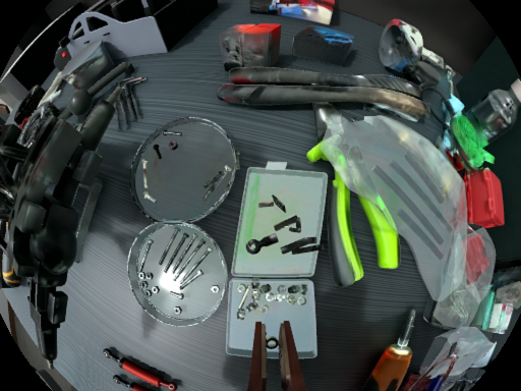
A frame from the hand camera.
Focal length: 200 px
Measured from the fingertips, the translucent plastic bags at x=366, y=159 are 0.128m away.
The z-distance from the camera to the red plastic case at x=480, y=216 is 0.099m.
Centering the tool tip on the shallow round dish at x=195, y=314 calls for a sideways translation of 0.052m to the left.
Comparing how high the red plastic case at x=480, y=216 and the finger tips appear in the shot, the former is higher.
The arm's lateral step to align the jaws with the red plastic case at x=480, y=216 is 0.198m to the right.
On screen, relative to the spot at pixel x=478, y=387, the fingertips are higher.
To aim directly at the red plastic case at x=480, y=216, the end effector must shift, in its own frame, up.
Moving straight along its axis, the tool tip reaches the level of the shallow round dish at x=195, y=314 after 0.009m.
